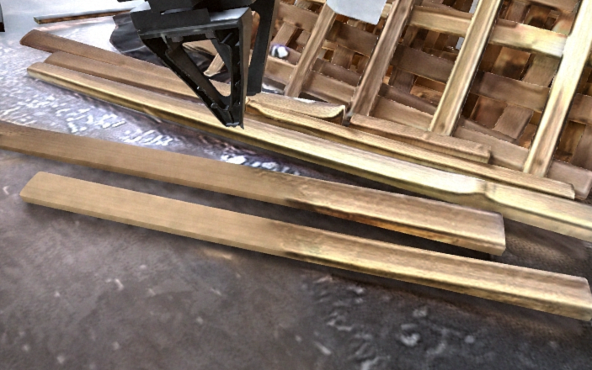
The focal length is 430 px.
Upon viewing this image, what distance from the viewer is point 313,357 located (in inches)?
8.72

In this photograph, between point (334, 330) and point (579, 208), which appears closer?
point (334, 330)

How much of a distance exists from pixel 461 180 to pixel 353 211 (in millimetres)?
90

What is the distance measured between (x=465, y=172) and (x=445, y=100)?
0.086 meters

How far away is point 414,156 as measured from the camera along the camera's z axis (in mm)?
356

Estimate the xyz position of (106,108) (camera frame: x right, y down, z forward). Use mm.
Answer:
(-179, -73, 404)

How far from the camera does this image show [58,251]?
26.2 centimetres

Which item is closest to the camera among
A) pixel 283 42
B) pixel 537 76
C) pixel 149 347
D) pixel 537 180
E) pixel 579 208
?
pixel 149 347

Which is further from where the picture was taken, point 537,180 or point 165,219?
point 537,180

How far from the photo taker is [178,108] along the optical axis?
0.386 m

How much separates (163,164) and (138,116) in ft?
0.326

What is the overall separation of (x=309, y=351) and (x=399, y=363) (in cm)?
4.7

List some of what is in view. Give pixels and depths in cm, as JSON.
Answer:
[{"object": "strip", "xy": [418, 211], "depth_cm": 29.8}]

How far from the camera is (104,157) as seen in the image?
327 millimetres

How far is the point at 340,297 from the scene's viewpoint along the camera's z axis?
0.253 m

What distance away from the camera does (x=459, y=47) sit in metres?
0.664

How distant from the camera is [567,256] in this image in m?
0.300

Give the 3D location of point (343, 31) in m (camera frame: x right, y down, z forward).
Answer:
(0.052, -0.171, 0.478)
